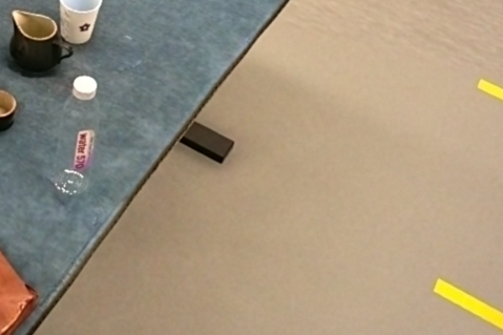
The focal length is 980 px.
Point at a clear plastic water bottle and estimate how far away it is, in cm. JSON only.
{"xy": [74, 121], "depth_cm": 135.8}
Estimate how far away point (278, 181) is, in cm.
254.2
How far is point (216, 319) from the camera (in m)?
2.217
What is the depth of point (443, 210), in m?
2.559
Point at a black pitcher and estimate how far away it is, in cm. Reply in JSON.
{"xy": [29, 40], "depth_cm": 160.0}
